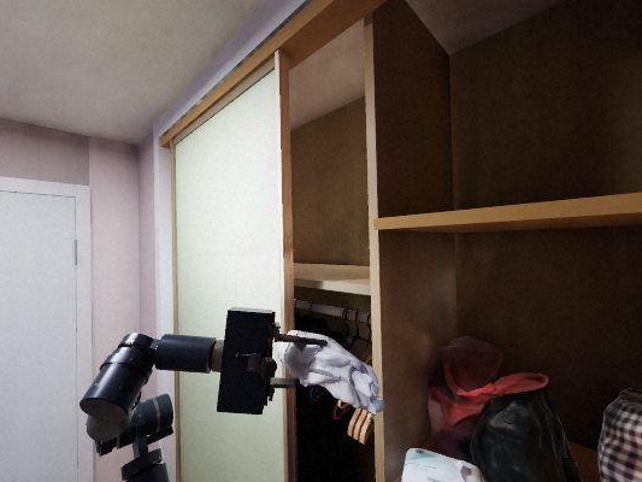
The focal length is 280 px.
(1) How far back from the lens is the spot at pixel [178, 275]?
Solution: 46.0 inches
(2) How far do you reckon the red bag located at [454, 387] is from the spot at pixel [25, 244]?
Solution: 69.8 inches
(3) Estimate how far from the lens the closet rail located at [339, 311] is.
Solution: 37.3 inches
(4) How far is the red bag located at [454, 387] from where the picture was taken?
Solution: 24.6 inches
